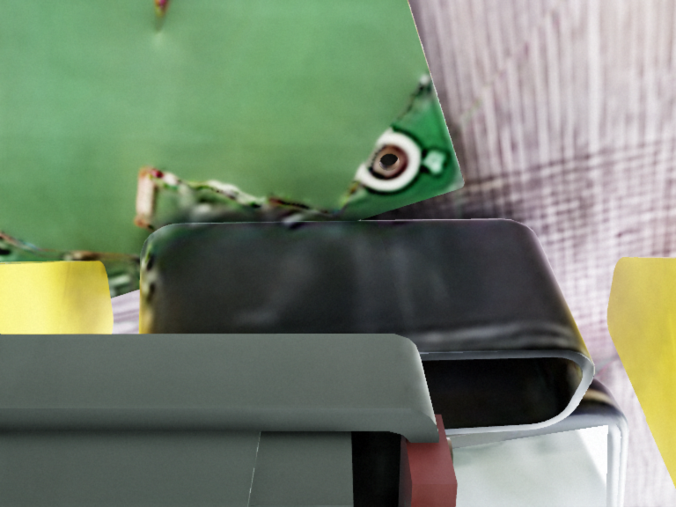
the point at (x=653, y=462) left-right offset from the gripper axis	right: 7.4 cm
measured depth of the point at (x=653, y=462)	17.2 cm
